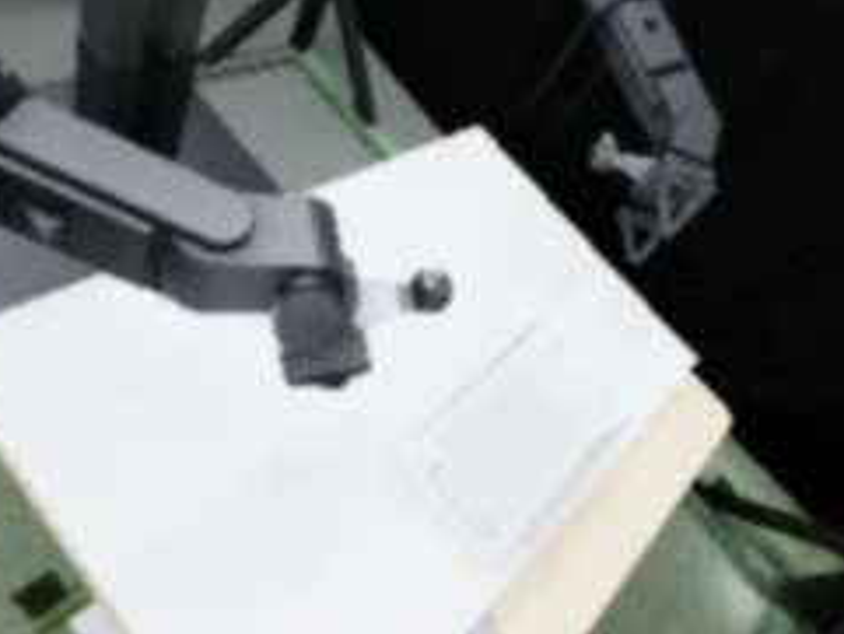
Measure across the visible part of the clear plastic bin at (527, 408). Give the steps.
True span: about 18.0 cm
Opposite edges: (466, 382), (573, 500)
Span in the image = sqrt((573 - 466)^2 + (500 - 382)^2) = 159 px
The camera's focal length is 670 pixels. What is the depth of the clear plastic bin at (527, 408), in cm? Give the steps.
Distance from the camera = focal length * true span / span in the image = 670 * 18.0 / 159 = 75.8 cm
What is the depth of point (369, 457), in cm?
70.0
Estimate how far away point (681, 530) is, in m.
1.690
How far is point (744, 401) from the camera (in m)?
1.863
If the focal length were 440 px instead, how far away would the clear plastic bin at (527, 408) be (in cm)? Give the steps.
Distance from the camera = focal length * true span / span in the image = 440 * 18.0 / 159 = 49.8 cm
